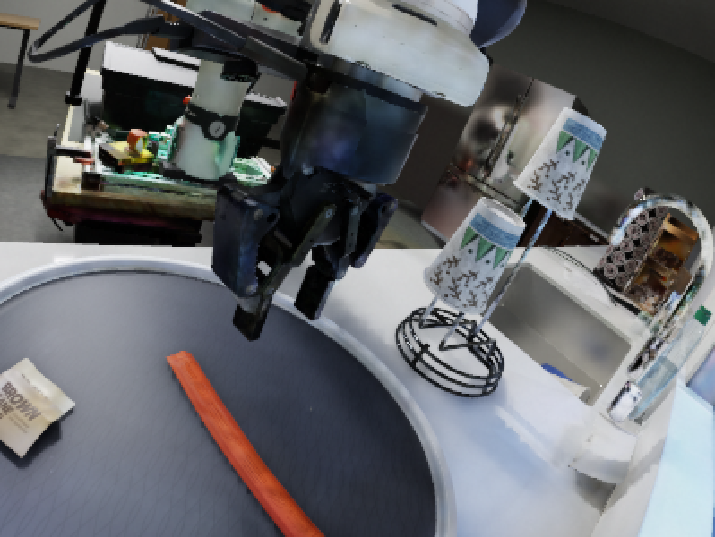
In this picture, how far from the camera is the sugar packet located at [6, 409]? Round it.
Answer: about 21 centimetres
So how far is the wire holder located at [470, 342] from the green capped bottle located at [649, 391]? Round it.
Answer: about 36 centimetres
Between the surface at [518, 353] and the sugar packet located at [6, 409], how far is it? Round it.
Answer: about 70 centimetres
Between the tap spout located at [681, 310] and the green capped bottle located at [649, 391], what's closest to the camera?
Answer: the green capped bottle
Say which is nearer to the lens: the surface at [185, 362] or the round dark grey tray located at [111, 500].
Answer: the round dark grey tray located at [111, 500]
How far does the surface at [597, 333] lie from the point of view of this shot? Round it.
Answer: about 109 centimetres
depth from camera for the red wrapped chopsticks located at [285, 514]
Round it.
Answer: about 26 centimetres
How far does the red wrapped chopsticks located at [285, 514] sit from the tap spout located at [681, 310]? Round it.
Answer: about 84 centimetres
